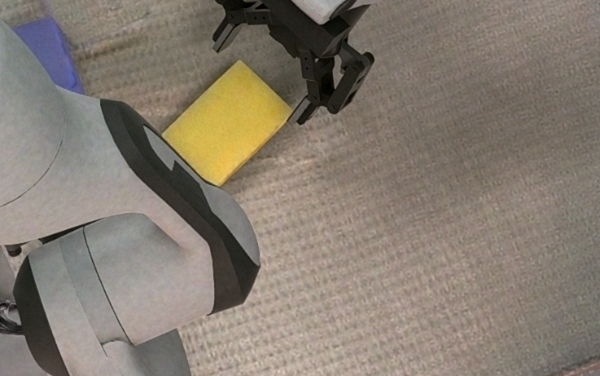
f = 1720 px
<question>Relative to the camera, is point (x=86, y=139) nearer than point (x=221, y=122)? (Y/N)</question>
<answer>Y</answer>
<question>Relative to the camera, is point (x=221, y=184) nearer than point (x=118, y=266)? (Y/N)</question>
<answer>N</answer>
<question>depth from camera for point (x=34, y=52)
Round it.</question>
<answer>1.5 m</answer>
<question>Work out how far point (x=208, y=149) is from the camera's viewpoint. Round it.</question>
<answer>1.5 m</answer>
